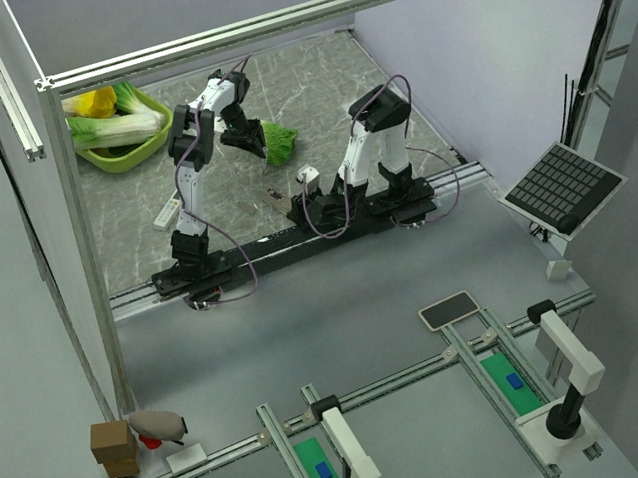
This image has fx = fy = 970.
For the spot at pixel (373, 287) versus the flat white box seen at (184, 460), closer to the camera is the flat white box seen at (184, 460).
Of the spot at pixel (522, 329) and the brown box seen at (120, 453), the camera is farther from the spot at pixel (522, 329).
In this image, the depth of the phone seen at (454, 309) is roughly 244cm.
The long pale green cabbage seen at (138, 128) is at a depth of 271cm.
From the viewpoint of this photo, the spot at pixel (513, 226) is 264cm away.
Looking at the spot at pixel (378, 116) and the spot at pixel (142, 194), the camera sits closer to the spot at pixel (378, 116).
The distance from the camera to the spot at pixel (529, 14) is 237cm.
